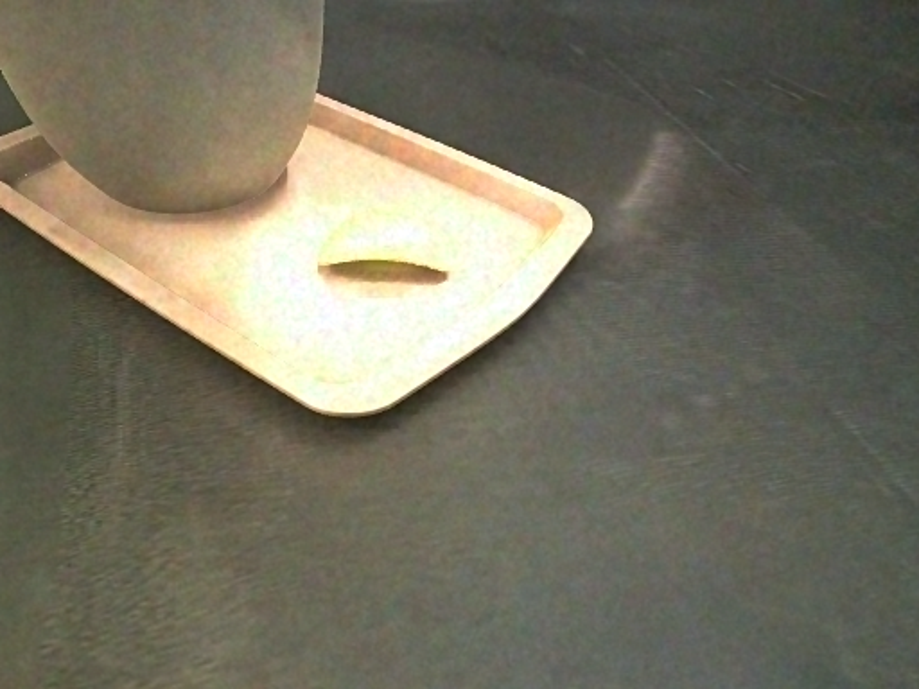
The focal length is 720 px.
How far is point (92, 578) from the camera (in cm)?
17.1
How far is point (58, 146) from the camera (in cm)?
25.6
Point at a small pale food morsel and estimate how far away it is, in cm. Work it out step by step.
Pixel: (410, 243)
Edges: (330, 233), (444, 240)
Apparent size = sqrt((444 - 330)^2 + (240 - 233)^2) = 114 px
Actual size: about 4.3 cm
Depth = focal length * actual size / apparent size = 720 * 4.3 / 114 = 27.2 cm
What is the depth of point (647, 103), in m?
0.402
